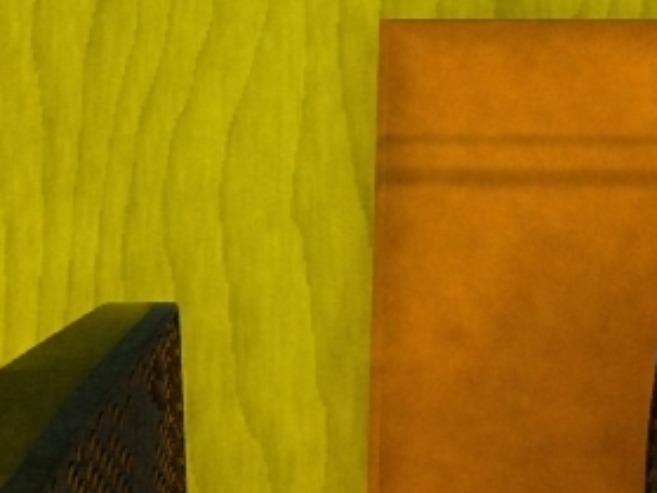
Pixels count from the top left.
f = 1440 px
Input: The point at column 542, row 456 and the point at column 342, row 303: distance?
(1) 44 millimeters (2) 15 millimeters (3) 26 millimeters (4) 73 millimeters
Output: 3
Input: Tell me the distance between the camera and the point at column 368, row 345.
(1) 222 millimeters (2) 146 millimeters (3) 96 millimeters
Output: 2
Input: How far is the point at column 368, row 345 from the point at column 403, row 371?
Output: 7 millimeters
